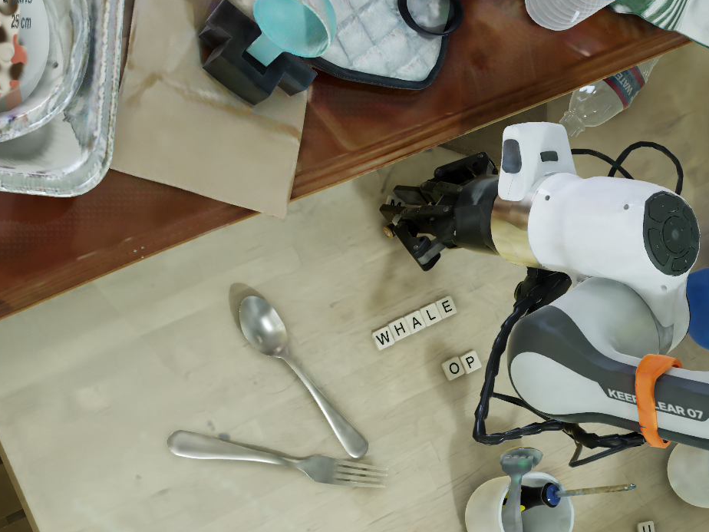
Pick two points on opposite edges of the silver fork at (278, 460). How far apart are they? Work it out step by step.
Actual span ≈ 21.6 cm
Edges: (167, 439), (385, 481)
Span in pixels = √((385 − 167)² + (481 − 439)²) = 222 px
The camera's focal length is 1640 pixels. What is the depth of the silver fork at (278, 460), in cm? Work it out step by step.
Depth = focal length × actual span ÷ span in pixels = 1640 × 21.6 ÷ 222 = 159.6 cm
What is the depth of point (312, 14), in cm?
138.0
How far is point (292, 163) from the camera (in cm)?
146.2
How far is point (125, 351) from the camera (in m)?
1.540
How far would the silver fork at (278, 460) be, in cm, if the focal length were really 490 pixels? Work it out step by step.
Depth = focal length × actual span ÷ span in pixels = 490 × 21.6 ÷ 222 = 47.7 cm
